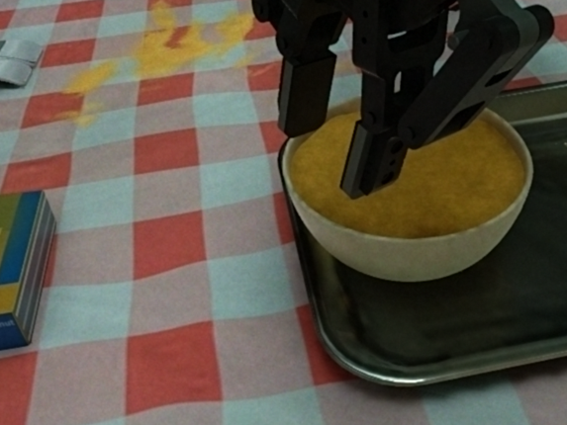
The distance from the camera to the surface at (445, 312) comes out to 33.1 centimeters.
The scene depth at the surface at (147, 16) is 61.3 centimeters.
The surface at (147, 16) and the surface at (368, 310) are 38.9 centimeters apart.
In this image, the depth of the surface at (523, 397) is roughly 29.5 centimeters.
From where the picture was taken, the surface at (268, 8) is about 27.2 centimeters away.
